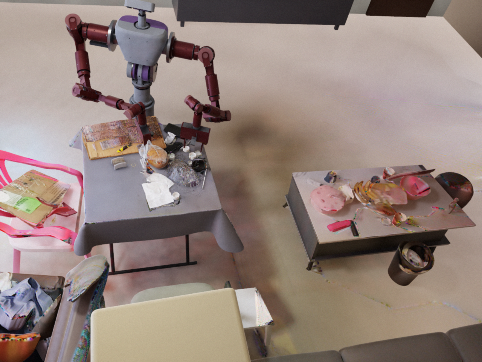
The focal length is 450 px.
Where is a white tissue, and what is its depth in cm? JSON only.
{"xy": [158, 192], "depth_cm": 244.2}
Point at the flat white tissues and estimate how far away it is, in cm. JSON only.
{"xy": [157, 176], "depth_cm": 251.4}
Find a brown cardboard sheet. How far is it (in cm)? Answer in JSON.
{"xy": [95, 152], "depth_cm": 255.0}
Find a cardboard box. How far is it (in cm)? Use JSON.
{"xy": [20, 195], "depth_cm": 243.4}
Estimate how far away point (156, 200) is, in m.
2.41
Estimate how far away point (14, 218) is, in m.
2.56
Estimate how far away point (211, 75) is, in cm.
266.7
